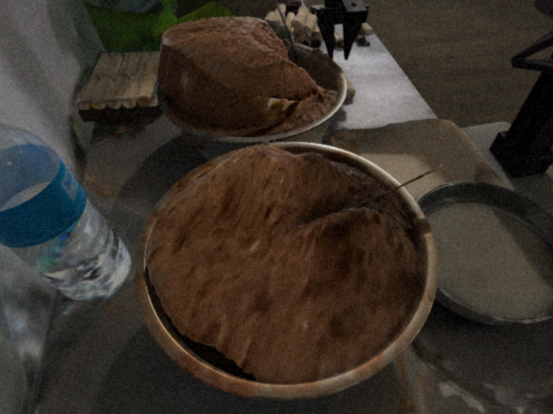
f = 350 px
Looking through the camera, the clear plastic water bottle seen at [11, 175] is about 30.8 cm away.
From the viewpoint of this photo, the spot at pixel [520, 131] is 105.3 cm away.
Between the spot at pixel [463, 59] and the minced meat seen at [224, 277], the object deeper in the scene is the spot at pixel [463, 59].
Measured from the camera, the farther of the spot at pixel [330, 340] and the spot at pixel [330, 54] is the spot at pixel [330, 54].
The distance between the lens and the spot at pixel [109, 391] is 39.5 cm.
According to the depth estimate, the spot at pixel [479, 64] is 197.6 cm from the camera.
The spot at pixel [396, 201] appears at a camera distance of 39.8 cm.
